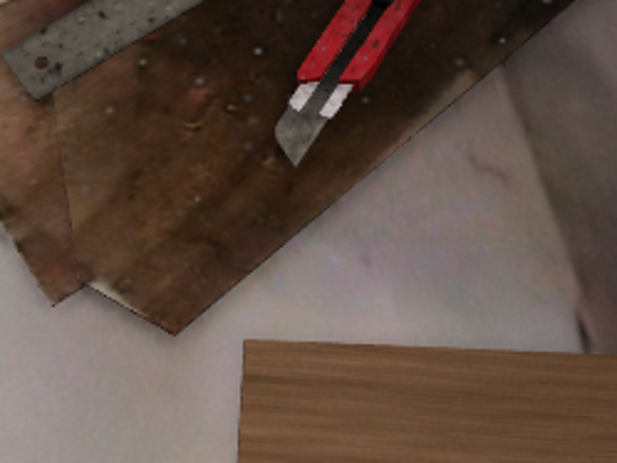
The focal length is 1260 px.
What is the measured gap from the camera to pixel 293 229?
1.768 ft

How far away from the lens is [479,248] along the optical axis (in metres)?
0.541

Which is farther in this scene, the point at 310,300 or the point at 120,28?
the point at 120,28

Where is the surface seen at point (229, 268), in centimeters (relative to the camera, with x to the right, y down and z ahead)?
(-3.3, 1.6, 53.0)

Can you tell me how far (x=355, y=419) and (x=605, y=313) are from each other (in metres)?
0.112

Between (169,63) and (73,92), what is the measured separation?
0.153ft

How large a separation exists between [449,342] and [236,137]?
130 mm

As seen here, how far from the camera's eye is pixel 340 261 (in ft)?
1.764

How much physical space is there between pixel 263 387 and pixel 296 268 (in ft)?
0.184

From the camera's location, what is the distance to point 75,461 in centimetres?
49.5

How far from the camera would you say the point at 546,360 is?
51.6 centimetres

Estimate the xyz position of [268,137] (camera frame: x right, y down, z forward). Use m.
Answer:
(-0.018, -0.042, 0.560)

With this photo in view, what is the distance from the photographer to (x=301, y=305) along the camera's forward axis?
20.78 inches

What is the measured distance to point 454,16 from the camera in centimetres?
59.1

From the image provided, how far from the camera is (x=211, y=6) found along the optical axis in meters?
0.593

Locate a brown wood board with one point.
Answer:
(199,90)

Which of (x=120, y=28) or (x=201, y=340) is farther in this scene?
(x=120, y=28)
